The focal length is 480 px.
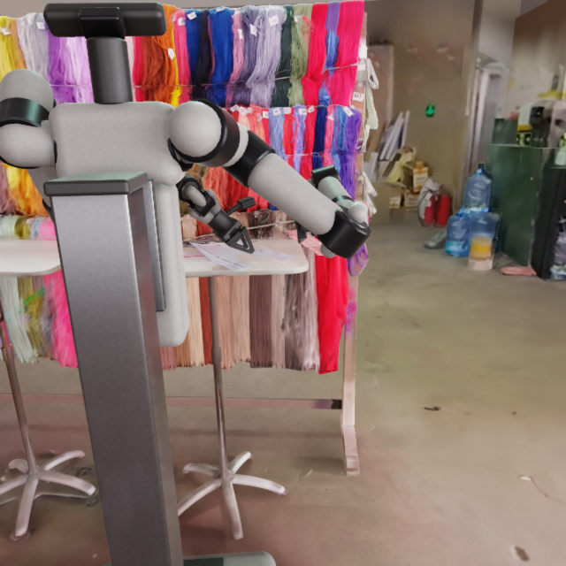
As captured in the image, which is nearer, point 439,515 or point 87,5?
point 87,5

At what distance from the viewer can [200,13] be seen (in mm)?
1522

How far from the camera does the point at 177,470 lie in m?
1.898

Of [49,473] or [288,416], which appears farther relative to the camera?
[288,416]

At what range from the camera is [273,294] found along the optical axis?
65.13 inches

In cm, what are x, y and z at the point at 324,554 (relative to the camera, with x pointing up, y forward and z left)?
(-85.4, 151.1, -13.0)

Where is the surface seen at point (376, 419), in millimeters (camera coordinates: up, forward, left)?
(-626, 2197, -427)

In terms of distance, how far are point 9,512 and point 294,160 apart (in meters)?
1.595

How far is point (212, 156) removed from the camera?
2.399 ft

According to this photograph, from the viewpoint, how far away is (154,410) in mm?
740

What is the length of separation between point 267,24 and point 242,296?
881mm

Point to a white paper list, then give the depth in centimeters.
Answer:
(222,252), 146.8 centimeters

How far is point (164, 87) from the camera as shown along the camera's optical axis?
1594 millimetres

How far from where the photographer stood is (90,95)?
1.625 metres

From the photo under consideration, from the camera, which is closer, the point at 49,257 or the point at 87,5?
the point at 87,5

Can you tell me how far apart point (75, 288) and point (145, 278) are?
0.320ft

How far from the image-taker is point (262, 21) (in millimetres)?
1511

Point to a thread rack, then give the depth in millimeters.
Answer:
(358, 262), 1696 millimeters

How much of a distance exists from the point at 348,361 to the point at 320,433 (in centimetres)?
37.5
